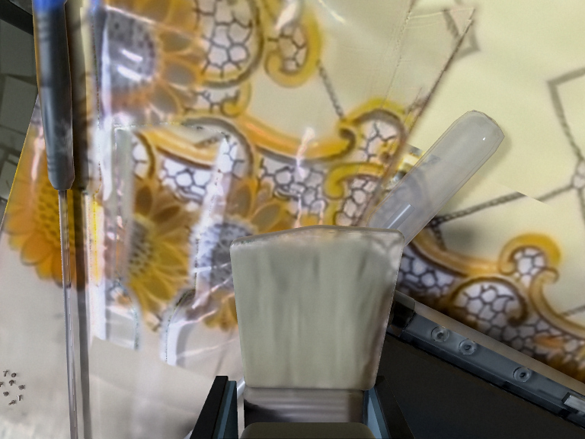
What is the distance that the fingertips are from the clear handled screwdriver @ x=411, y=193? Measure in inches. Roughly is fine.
4
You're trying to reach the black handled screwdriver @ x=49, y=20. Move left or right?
left
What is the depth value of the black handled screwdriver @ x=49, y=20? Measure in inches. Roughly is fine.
7
